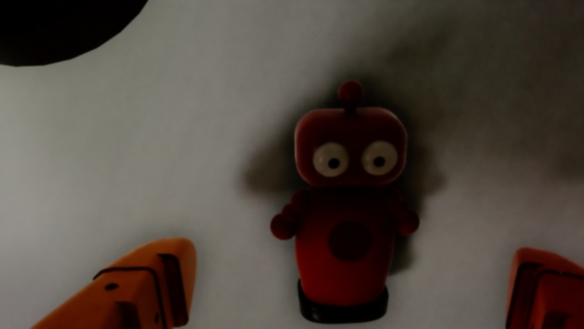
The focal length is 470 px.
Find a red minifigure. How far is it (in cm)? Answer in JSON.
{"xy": [339, 170], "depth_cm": 6.8}
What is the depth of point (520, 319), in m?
0.06
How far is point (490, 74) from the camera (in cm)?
8.2
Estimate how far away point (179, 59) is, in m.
0.08
